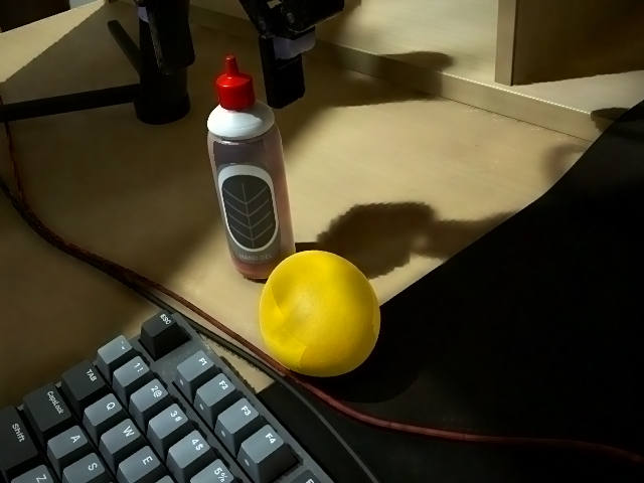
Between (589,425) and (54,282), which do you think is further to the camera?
(54,282)

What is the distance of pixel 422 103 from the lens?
62.3 centimetres

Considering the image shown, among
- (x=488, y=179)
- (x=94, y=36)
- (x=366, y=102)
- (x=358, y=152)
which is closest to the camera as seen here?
(x=488, y=179)

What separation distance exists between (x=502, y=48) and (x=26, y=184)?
1.242 ft

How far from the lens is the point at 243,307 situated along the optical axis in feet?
1.410

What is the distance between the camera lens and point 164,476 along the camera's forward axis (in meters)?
0.302

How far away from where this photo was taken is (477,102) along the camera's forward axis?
1.972 ft

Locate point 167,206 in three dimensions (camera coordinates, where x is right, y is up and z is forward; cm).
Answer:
(-10.9, 2.5, 52.6)

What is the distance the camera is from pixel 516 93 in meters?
0.571

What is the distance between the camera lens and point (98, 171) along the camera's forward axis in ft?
1.889

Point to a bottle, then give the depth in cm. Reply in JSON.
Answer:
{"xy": [248, 161], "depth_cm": 39.7}

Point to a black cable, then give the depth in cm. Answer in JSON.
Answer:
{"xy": [316, 414], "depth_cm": 34.8}

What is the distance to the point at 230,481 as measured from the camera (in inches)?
11.26

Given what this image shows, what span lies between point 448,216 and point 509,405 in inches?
6.45

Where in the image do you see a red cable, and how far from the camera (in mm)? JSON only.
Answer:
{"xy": [428, 431], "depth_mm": 337}

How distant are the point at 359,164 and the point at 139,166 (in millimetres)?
172

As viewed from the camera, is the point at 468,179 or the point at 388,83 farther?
the point at 388,83

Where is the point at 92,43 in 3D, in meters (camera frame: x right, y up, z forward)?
(-0.250, 0.215, 0.809)

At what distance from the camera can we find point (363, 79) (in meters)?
0.671

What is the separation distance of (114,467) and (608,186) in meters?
0.346
